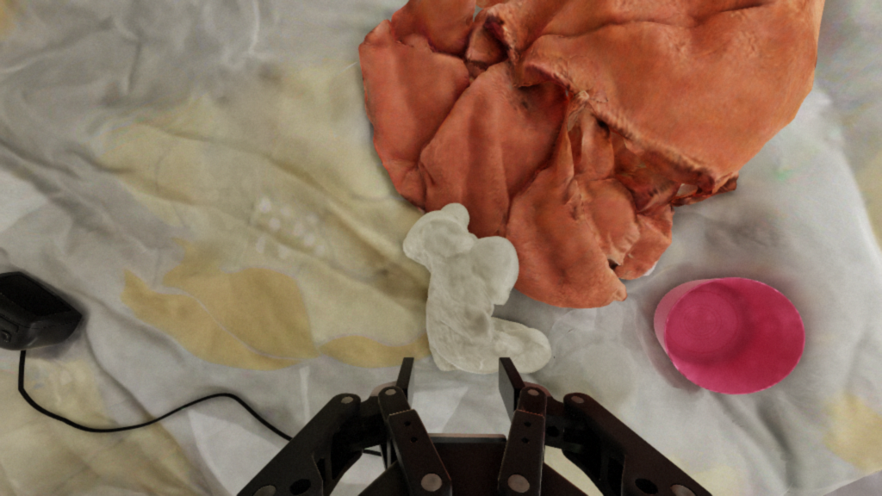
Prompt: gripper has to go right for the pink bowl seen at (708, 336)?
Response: yes

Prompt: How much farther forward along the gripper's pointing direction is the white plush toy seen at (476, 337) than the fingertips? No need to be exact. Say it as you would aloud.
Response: seven centimetres

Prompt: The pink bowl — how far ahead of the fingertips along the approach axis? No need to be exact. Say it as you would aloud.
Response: fourteen centimetres

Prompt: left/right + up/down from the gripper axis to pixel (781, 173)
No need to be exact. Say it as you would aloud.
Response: thirty-four centimetres to the right and fifteen centimetres up

